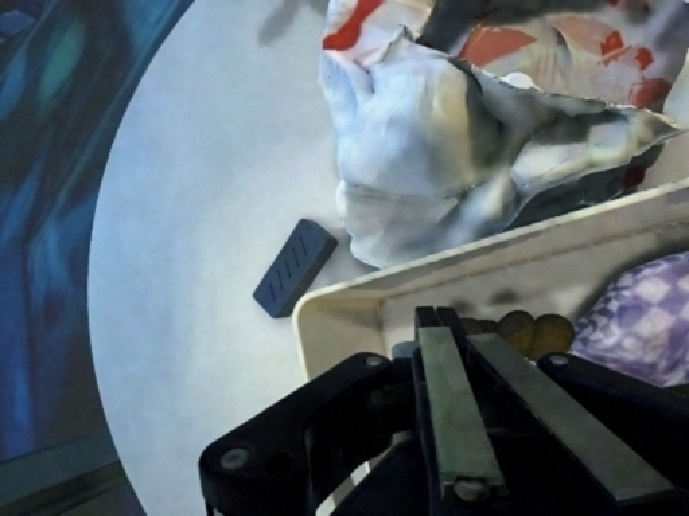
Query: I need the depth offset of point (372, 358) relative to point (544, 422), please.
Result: 4.0cm
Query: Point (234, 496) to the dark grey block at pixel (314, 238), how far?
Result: 42.5cm
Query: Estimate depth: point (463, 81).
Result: 24.7cm
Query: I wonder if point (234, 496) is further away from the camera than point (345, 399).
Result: no
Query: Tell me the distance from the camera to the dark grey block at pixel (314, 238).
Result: 49.7cm
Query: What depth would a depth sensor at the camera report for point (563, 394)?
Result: 8.8cm
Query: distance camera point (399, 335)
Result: 47.0cm
